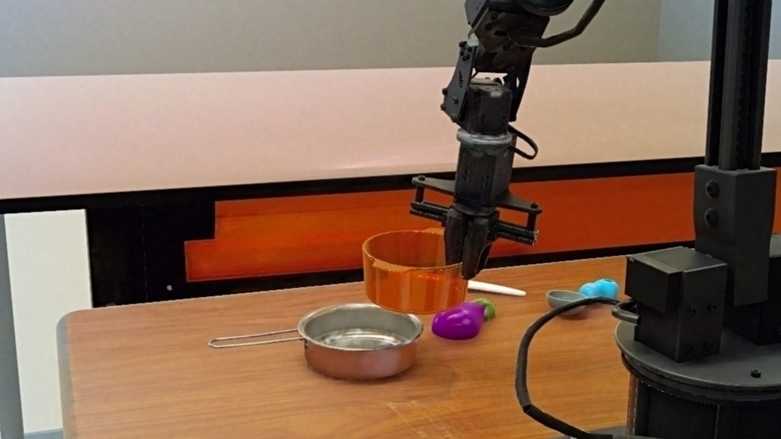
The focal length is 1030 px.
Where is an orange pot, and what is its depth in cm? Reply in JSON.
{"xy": [393, 257], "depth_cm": 83.0}
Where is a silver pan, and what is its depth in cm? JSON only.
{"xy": [331, 332], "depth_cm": 85.5}
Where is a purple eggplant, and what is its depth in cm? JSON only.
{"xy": [456, 320], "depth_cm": 86.2}
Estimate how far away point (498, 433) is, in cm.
70.5
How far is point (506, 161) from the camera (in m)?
0.758
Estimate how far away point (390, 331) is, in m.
0.857
